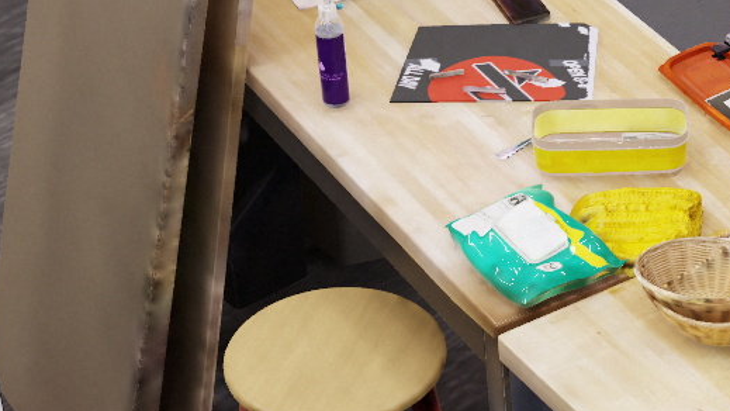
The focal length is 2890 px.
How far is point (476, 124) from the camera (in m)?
4.458
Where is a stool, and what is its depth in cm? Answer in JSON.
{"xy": [393, 361], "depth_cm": 444.9}
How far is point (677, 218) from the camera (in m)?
4.152
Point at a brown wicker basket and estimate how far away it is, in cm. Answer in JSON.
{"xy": [713, 272], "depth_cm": 405.5}
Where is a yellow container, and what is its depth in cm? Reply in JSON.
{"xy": [573, 134], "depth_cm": 440.0}
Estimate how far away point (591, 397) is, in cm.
389.8
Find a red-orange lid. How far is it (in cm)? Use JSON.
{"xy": [722, 80], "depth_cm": 450.1}
